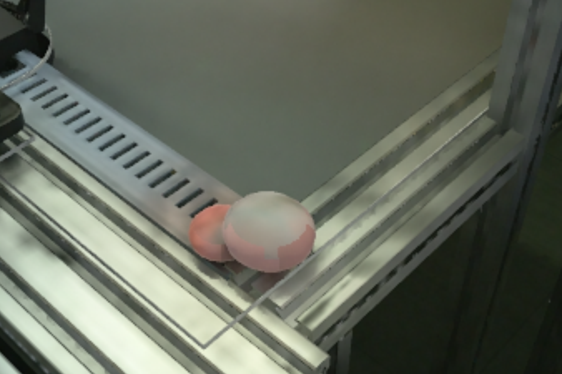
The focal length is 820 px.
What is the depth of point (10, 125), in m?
0.447
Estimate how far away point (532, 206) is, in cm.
149.7
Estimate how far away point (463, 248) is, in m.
0.562
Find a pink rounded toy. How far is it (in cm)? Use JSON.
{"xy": [266, 241], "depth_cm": 37.9}
